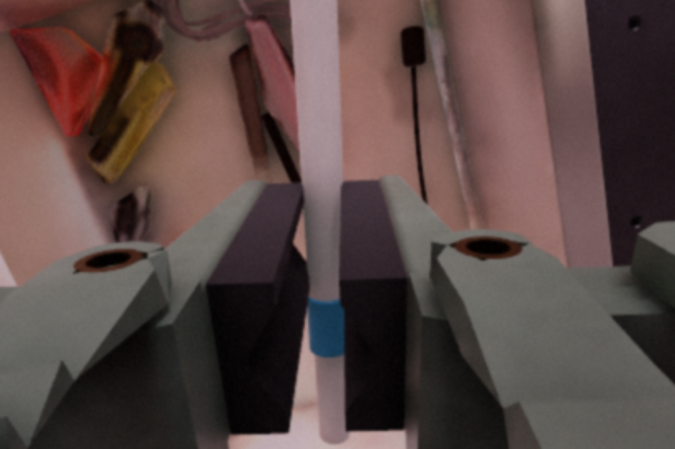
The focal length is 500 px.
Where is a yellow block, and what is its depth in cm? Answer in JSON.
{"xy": [133, 108], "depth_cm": 25.4}
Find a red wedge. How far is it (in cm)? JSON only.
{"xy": [76, 74], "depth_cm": 25.0}
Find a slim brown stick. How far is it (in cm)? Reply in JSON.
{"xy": [254, 133], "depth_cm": 26.6}
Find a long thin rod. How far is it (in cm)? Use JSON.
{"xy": [457, 131], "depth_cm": 26.2}
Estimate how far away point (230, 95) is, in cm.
26.3
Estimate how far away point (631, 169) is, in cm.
49.8
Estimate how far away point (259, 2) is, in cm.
24.0
